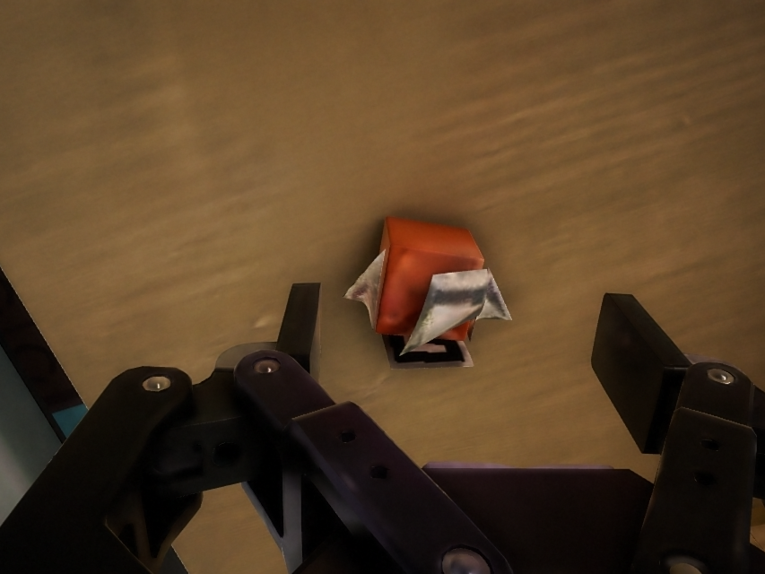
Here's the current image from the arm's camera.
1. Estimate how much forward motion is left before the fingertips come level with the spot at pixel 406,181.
About 48 mm
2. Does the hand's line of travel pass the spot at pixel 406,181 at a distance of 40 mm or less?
Yes
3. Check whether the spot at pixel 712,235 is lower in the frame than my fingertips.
No
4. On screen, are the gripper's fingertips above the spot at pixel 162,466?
Yes
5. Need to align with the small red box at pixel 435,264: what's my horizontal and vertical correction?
3 mm to the left, 4 mm up
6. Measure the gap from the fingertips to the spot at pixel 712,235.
About 107 mm
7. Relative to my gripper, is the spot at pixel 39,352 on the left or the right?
Left
